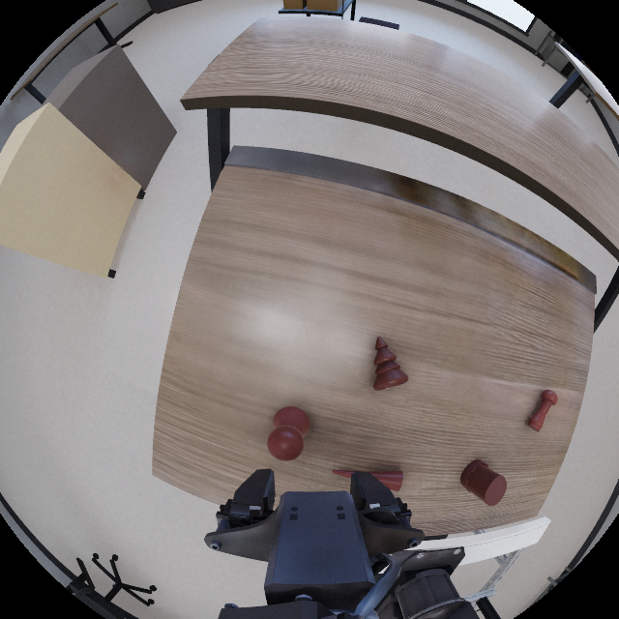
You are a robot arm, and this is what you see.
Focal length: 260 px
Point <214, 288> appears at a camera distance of 26.1 centimeters.
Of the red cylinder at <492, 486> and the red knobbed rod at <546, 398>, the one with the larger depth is the red knobbed rod.
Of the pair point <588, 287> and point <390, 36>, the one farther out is point <588, 287>.
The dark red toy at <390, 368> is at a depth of 22.2 centimeters.
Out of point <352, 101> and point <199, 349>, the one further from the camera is point <199, 349>.
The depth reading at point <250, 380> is 25.1 centimeters.
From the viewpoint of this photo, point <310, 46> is 15.2 centimeters away.
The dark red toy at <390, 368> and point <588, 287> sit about 40.5 centimeters from each other.
